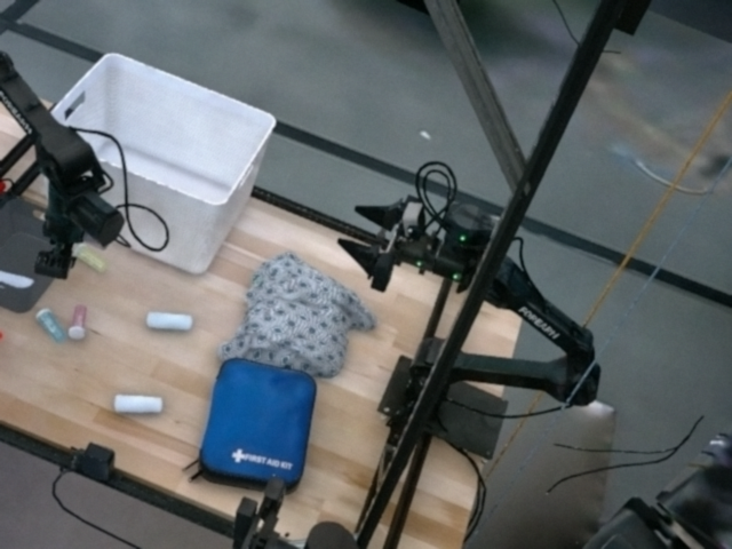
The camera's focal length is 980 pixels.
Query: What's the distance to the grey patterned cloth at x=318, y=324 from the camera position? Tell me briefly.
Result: 5.9 feet.
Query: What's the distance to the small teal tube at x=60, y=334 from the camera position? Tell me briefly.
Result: 5.6 feet, roughly.
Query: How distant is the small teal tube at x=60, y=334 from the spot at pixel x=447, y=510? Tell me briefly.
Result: Around 2.4 feet, point to point.
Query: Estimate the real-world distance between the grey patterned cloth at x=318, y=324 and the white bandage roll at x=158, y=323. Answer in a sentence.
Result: That's roughly 1.0 feet.
